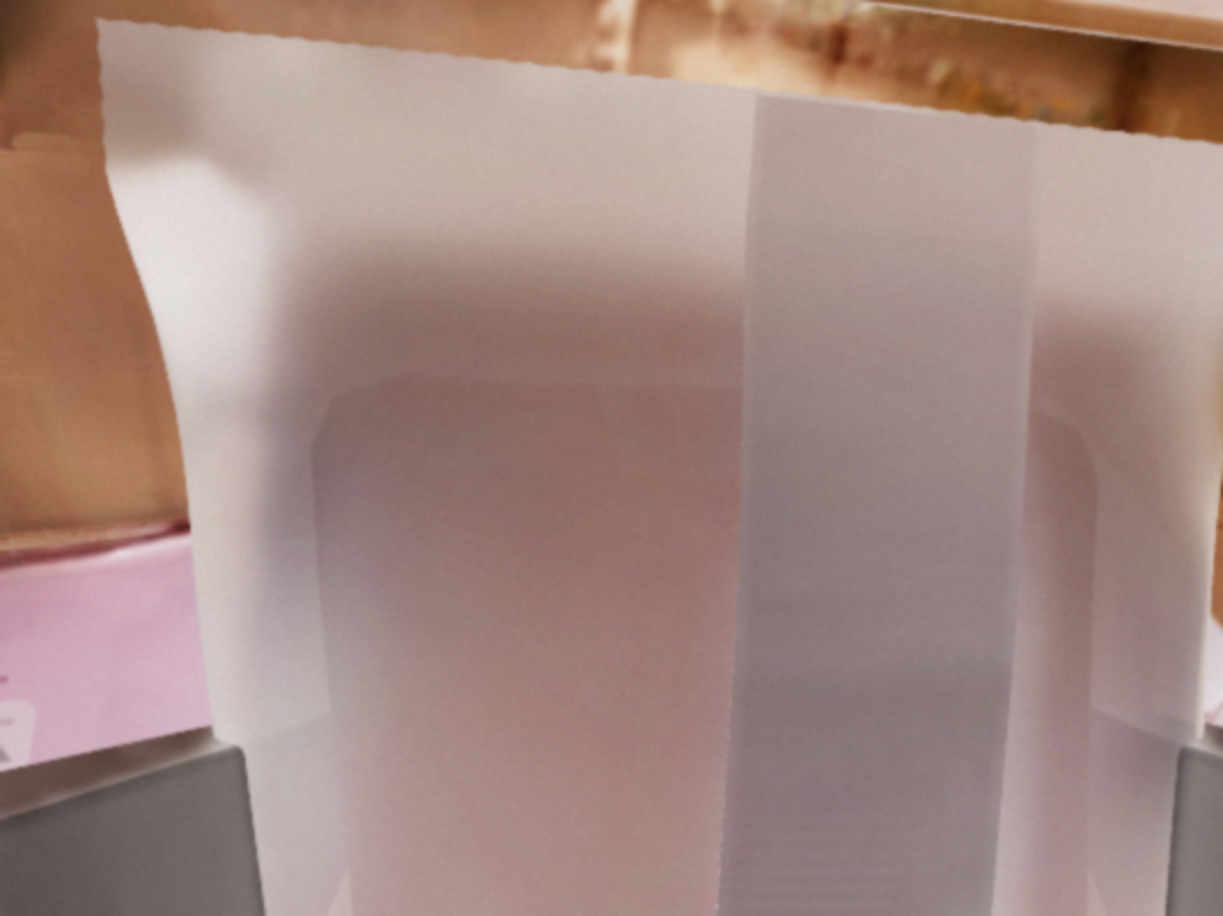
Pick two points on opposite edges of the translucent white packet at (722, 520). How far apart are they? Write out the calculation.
True size ≈ 6.5 cm
Opposite edges: (183, 466), (1213, 571)
Apparent size = √((1213 − 183)² + (571 − 466)²) = 1035 px
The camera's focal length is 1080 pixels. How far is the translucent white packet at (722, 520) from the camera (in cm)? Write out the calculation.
Distance = focal length × true size ÷ apparent size = 1080 × 6.5 ÷ 1035 = 6.8 cm
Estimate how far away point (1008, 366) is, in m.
0.068
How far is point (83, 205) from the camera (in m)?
0.202
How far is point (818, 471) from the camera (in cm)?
6.4
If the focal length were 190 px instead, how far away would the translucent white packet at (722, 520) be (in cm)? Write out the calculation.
Distance = focal length × true size ÷ apparent size = 190 × 6.5 ÷ 1035 = 1.2 cm
